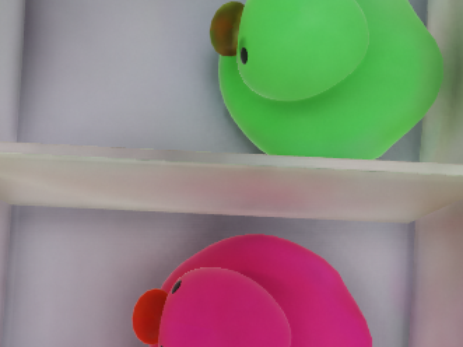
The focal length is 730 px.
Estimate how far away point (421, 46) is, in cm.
16.7
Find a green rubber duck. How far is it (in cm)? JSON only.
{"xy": [308, 56], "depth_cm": 14.5}
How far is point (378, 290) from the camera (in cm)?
19.0
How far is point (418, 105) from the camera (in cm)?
17.0
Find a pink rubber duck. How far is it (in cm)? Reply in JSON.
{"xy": [224, 346], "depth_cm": 13.9}
